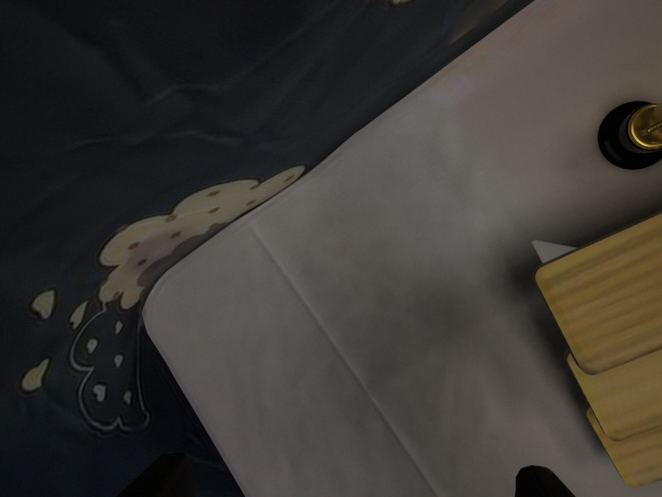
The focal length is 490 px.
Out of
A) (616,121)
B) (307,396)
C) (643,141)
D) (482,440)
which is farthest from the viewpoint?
(307,396)

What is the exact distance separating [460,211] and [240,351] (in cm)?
22.2

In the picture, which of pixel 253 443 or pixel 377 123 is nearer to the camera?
pixel 377 123

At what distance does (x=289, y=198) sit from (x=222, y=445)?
0.752 ft

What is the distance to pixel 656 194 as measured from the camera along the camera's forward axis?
343 millimetres

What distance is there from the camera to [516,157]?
14.34 inches

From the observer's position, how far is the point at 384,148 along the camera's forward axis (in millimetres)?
388

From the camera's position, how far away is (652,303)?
0.716 ft

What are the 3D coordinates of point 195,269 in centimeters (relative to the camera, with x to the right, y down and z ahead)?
(-12.1, 1.9, 43.3)

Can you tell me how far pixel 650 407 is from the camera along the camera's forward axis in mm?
261

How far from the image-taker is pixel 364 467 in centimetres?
40.4

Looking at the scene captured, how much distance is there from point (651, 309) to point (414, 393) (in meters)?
0.209

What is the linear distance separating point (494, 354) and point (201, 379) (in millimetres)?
253

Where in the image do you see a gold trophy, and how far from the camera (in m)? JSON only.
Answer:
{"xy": [625, 142], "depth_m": 0.325}

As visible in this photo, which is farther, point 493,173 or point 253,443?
point 253,443

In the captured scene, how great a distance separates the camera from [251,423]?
427 millimetres

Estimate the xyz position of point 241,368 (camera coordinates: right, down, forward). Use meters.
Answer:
(-0.079, 0.105, 0.427)

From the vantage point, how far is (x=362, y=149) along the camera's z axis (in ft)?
1.285
